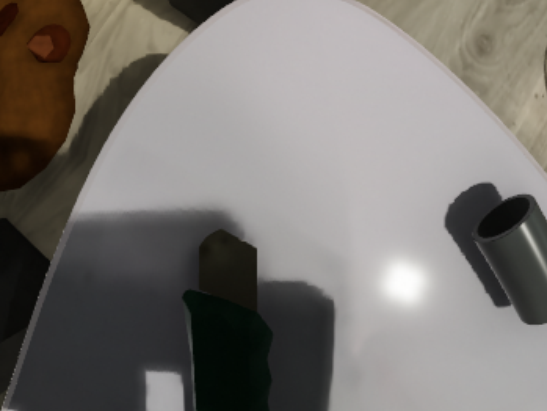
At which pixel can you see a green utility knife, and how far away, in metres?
(239, 377), 0.136 metres

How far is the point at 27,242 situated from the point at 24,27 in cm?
24.5

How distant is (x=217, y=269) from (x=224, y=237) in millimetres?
12

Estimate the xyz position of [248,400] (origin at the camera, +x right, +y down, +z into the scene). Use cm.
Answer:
(-0.9, 7.2, 13.7)

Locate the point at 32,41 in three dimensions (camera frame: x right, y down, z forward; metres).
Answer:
(-0.218, -0.162, 0.309)

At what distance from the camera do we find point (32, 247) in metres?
0.410

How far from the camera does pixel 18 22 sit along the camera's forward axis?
1.046ft

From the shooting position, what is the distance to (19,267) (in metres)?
0.354

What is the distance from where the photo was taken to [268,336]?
142 millimetres

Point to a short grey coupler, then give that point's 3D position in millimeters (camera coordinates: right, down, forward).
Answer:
[533, 250], at (98, 13, 129)

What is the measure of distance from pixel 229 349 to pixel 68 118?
317 mm

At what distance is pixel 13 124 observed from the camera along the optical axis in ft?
1.018

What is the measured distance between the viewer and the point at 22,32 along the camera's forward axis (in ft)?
1.049

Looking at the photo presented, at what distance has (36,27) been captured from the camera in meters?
0.327

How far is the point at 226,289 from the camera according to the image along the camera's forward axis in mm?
144

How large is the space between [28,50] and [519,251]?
40.6 centimetres
